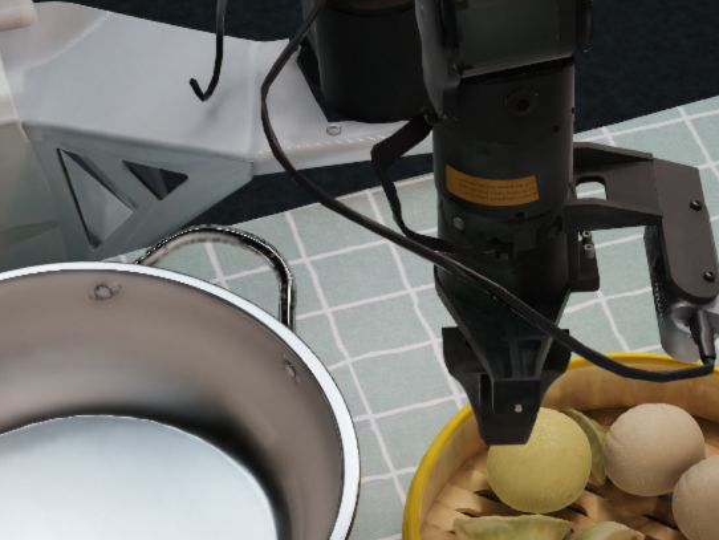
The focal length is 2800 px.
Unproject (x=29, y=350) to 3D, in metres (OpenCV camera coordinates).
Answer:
(-0.170, 0.042, 1.446)

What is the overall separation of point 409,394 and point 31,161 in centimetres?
36.6

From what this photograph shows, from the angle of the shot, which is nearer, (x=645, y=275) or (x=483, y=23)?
(x=483, y=23)

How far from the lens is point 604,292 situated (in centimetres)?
150.3

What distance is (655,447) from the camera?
52.71 inches

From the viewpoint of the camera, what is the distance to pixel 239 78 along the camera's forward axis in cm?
160.2

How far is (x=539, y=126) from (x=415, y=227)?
417 mm

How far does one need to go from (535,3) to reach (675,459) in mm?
329

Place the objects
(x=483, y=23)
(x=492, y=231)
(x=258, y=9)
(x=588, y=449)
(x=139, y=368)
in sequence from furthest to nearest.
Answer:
(x=258, y=9)
(x=139, y=368)
(x=588, y=449)
(x=492, y=231)
(x=483, y=23)

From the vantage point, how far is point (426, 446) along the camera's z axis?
1.432 meters

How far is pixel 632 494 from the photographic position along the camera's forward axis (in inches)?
54.10

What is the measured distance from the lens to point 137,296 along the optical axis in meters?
1.429

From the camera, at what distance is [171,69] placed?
5.406 feet

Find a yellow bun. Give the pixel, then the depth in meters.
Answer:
(565, 449), 1.346 meters

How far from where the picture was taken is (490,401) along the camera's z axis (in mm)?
1235

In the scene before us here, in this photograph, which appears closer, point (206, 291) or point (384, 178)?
point (384, 178)

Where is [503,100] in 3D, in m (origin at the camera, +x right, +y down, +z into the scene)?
(0.057, -0.068, 1.116)

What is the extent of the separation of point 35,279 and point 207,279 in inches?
4.95
